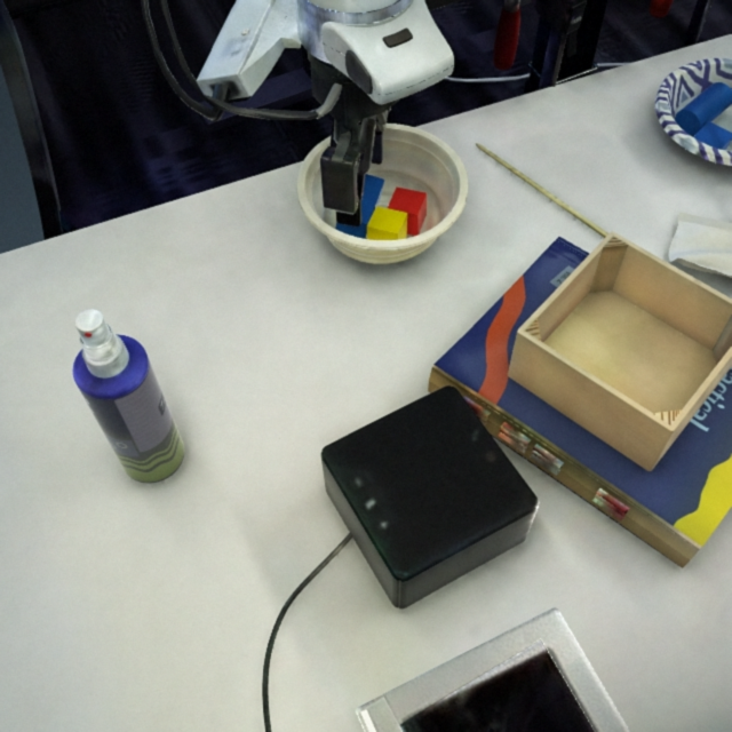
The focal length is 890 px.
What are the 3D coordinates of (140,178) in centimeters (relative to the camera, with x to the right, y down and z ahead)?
(-49.1, -40.7, 193.2)

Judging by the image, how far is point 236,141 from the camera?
199.3 centimetres

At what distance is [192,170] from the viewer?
1943 millimetres

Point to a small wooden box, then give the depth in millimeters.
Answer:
[609, 376], 703 millimeters

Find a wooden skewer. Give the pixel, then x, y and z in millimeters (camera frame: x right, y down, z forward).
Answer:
(540, 188), at (171, -175, 872)

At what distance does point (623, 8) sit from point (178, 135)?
1162mm

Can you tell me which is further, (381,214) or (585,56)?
(585,56)

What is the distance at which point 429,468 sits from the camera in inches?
24.96

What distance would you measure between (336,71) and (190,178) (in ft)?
4.374

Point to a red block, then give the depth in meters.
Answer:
(413,207), 0.817 meters

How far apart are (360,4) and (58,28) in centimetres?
189.0

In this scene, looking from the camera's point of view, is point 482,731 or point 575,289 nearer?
point 482,731

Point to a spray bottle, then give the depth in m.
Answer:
(149, 453), 0.665 m

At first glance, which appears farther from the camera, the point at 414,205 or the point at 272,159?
the point at 272,159

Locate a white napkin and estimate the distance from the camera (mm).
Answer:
(705, 240), 828 mm

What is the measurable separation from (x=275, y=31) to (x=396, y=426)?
308mm

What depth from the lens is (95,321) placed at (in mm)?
561

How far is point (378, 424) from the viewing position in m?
0.655

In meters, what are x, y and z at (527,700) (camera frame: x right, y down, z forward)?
(0.112, 0.231, 0.614)

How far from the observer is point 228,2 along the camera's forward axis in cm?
227.0

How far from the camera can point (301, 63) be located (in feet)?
7.011

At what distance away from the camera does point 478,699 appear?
2.015ft
